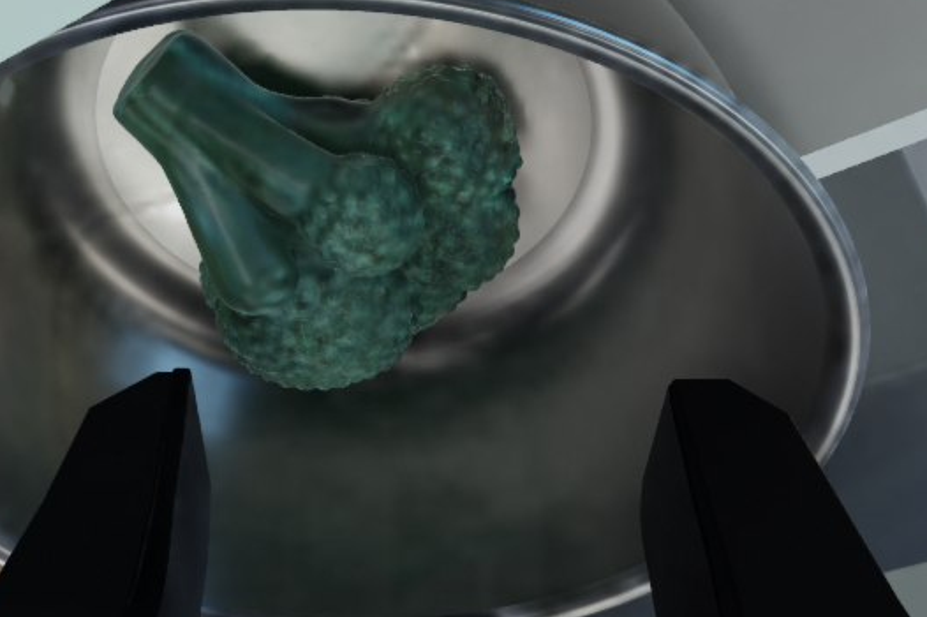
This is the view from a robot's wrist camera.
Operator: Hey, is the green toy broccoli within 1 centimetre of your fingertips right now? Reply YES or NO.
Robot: NO
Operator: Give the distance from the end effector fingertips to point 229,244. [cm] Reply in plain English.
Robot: From the fingertips, the distance to point 229,244 comes to 3.3 centimetres.
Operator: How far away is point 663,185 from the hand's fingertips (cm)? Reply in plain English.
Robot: Distance from the fingertips to point 663,185: 5.8 centimetres.
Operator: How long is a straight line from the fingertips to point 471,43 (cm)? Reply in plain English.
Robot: Distance from the fingertips to point 471,43: 5.4 centimetres.
